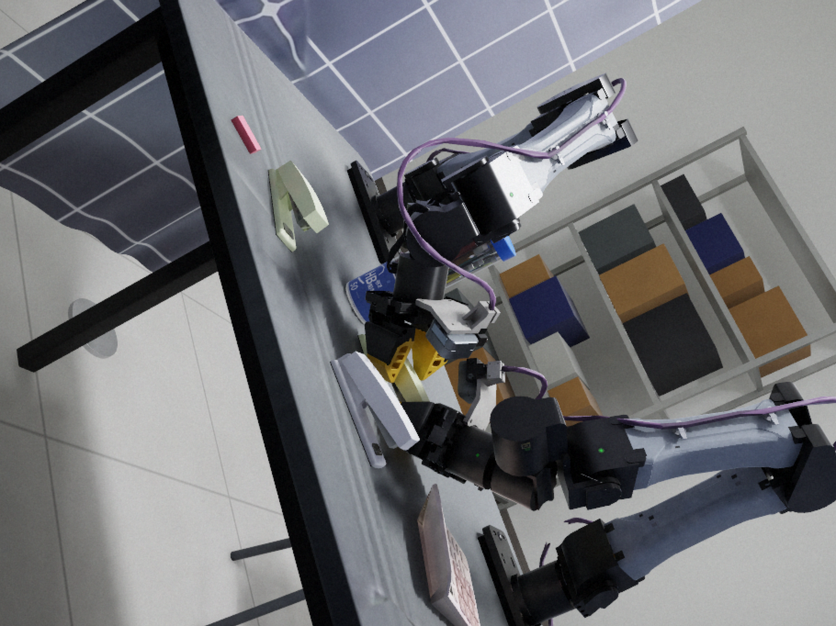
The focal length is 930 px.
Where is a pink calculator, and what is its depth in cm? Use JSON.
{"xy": [463, 606], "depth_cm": 94.9}
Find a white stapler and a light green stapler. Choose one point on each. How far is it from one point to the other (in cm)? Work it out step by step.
White stapler: at (391, 418), depth ≈ 94.4 cm
Light green stapler: at (284, 194), depth ≈ 104.6 cm
Gap across the image ≈ 27.4 cm
Depth gap = 104.6 - 94.4 = 10.2 cm
Straight-line distance = √(gap across the image² + depth gap²) = √(27.4² + 10.2²) = 29.2 cm
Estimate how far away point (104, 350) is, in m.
1.990
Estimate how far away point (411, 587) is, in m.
0.891
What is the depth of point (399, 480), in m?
1.005
